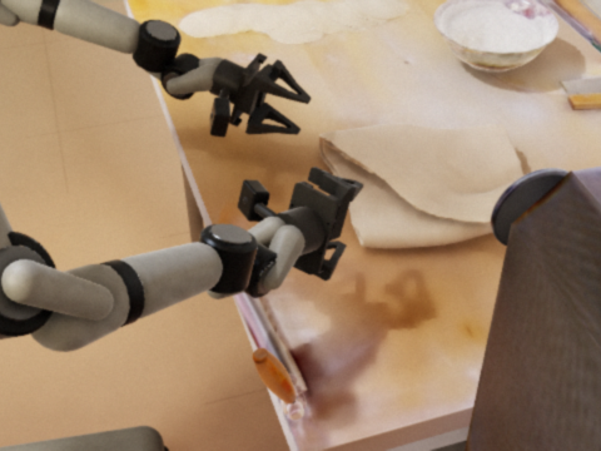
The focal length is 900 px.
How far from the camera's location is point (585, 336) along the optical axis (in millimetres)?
759

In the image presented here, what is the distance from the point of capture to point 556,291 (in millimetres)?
795

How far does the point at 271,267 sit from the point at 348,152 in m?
0.368

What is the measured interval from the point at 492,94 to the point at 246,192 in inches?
24.16

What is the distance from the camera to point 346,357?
3.676 feet

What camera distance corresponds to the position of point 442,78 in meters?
1.617

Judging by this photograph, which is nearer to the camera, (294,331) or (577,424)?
(577,424)

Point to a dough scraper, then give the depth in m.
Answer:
[599,95], 1.539 m

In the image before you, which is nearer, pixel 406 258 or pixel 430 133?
pixel 406 258

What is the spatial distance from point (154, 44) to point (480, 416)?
28.36 inches

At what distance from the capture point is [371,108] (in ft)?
5.070

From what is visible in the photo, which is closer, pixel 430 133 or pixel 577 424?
pixel 577 424

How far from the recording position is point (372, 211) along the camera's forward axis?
1.299 meters

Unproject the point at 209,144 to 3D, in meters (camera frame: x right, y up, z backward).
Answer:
(-0.147, 0.131, -1.471)

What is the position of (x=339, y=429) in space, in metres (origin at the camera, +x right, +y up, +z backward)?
(0.045, -0.234, -1.039)

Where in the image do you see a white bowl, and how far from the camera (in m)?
(477, 55), 1.556 m

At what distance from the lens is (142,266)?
876 millimetres

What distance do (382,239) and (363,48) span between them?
0.574 meters

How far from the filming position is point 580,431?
795 millimetres
